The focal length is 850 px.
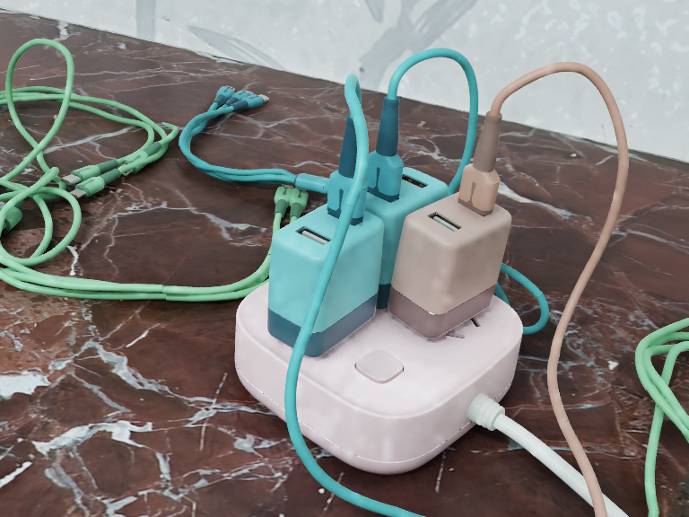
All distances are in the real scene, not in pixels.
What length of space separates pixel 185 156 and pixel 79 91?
4.91 inches

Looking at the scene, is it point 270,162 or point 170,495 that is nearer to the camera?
point 170,495

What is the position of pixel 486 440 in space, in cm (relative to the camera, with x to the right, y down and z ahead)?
(5.6, 7.1, 33.3)

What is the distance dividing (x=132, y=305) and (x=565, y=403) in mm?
196

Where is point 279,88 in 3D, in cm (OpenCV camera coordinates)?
(-4.7, -12.3, 61.7)

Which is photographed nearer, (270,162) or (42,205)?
(42,205)

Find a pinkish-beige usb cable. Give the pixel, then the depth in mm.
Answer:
(596, 487), 257 mm

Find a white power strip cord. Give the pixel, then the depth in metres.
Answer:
(534, 446), 0.306 metres

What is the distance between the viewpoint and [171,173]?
0.498 meters

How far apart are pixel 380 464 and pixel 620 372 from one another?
13.0 cm

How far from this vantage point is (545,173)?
0.532 metres

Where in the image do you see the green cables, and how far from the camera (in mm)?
(138, 160), 495 mm

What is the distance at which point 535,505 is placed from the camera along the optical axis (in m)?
0.307

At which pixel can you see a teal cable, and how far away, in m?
(251, 101), 0.579 m

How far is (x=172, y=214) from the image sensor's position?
0.460 meters

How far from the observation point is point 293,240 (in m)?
0.300

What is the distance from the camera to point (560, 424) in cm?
28.7

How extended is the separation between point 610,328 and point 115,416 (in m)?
0.227

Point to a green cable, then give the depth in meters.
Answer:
[653, 345], 0.360 meters

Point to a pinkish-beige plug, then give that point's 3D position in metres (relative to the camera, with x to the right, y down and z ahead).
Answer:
(461,279), at (0.044, 0.008, 0.320)

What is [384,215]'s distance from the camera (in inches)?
12.69

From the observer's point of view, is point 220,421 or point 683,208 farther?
point 683,208

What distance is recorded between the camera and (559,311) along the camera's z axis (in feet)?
1.343
